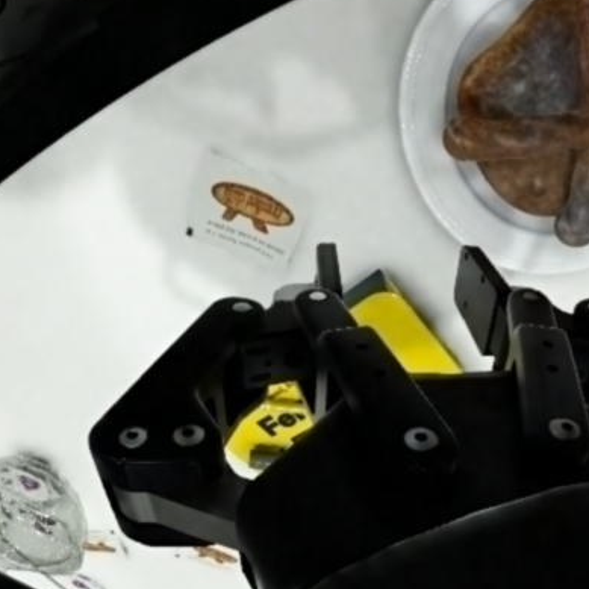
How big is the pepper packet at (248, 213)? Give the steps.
Real size ≈ 6.4 cm
Opposite edges: (193, 190), (299, 235)
Apparent size = √((299 - 193)² + (235 - 190)²) = 115 px
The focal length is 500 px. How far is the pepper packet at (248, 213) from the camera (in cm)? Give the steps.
Distance = focal length × real size / apparent size = 500 × 6.4 / 115 = 27.8 cm
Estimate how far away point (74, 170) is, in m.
0.267
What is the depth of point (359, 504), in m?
0.070
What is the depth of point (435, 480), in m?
0.071
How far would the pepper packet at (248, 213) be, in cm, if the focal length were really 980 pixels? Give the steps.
Distance = focal length × real size / apparent size = 980 × 6.4 / 115 = 54.5 cm
